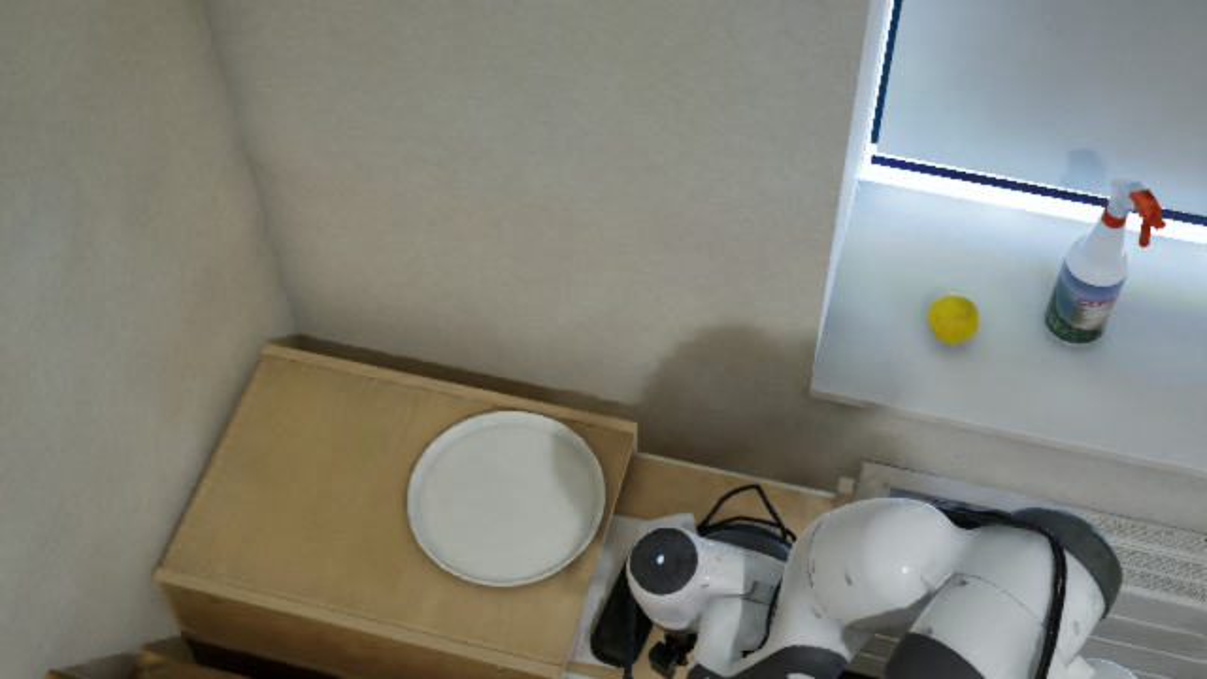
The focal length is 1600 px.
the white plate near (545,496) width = 0.9 feet
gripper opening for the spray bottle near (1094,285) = 0.3 feet
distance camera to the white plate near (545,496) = 7.0 feet
